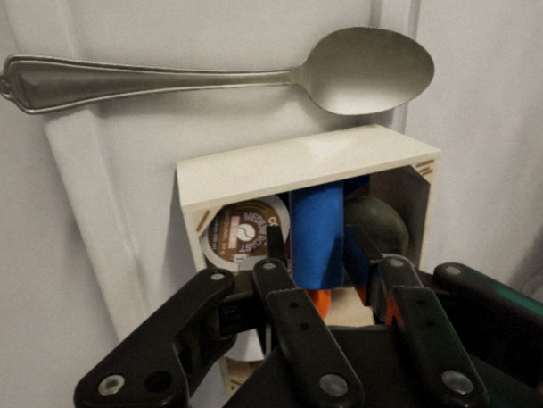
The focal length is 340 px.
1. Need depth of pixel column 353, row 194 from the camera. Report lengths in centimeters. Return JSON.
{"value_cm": 24.1}
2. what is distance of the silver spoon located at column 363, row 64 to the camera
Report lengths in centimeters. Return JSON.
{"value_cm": 20.2}
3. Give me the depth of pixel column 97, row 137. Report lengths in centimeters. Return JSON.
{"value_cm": 17.0}
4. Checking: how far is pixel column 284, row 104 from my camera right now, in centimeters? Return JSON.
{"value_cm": 20.3}
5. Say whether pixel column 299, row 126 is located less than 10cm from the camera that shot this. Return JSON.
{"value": false}
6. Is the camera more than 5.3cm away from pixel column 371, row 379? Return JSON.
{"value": true}
